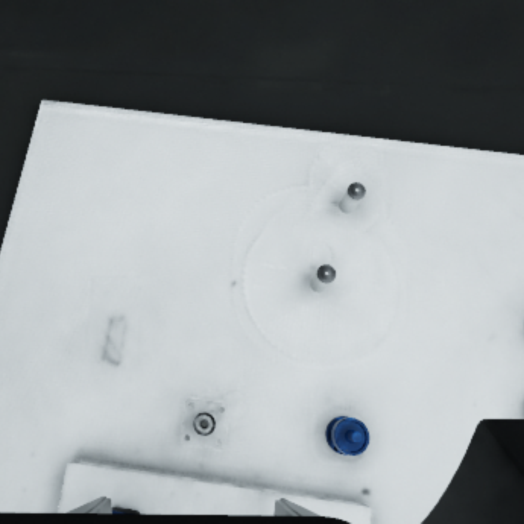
Edge to edge, how wide is the blue stepped cylinder @ (356, 432)?
Probably around 0.7 inches.
